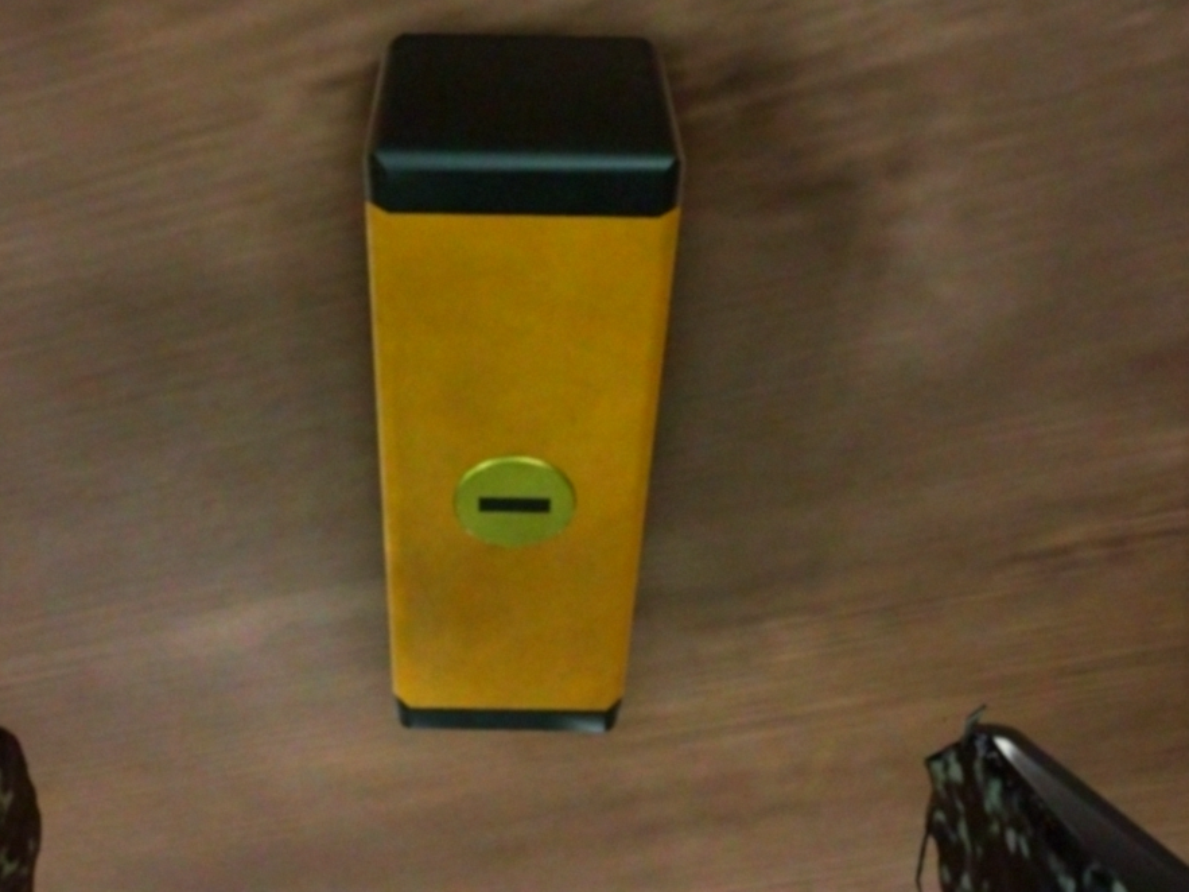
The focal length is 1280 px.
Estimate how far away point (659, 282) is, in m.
0.11
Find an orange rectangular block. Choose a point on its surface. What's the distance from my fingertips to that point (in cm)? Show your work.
Where the fingertips would meet: at (495, 780), depth ≈ 10.3 cm
Orange rectangular block: at (497, 289), depth ≈ 10.9 cm
Forward = object depth - fingertip depth = 10.9 - 10.3 = 0.6 cm
Right of the fingertips ≈ 0.0 cm
Down from the fingertips ≈ -4.0 cm
Straight-line distance = √(forward² + right² + down²) = √(0.6² + 0.0² + (-4.0)²) = 4.0 cm
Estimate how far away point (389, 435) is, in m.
0.12
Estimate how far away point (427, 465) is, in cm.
12.1
